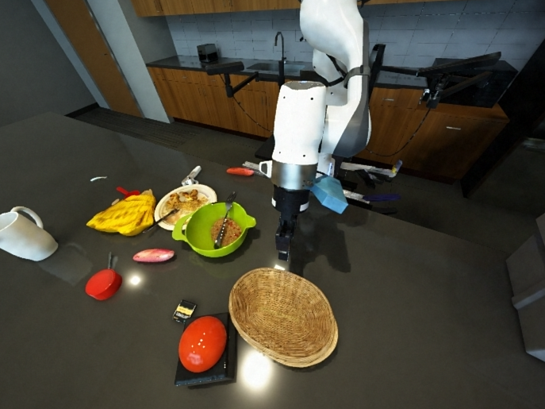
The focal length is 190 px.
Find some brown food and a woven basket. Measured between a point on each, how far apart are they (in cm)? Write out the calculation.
Brown food: at (188, 206), depth: about 73.9 cm
Woven basket: at (292, 350), depth: about 38.2 cm
Difference across the image: about 43.8 cm
Depth difference = 73.9 - 38.2 = 35.7 cm
Distance = sqrt(difference across the image^2 + depth difference^2) = sqrt(43.8^2 + 35.7^2) = 56.5 cm
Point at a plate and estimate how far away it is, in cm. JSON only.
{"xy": [204, 192], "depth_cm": 79.5}
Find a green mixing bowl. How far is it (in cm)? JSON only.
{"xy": [203, 245], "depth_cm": 61.1}
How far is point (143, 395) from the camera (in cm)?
39.1
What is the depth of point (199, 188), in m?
0.806
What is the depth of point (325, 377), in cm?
39.5
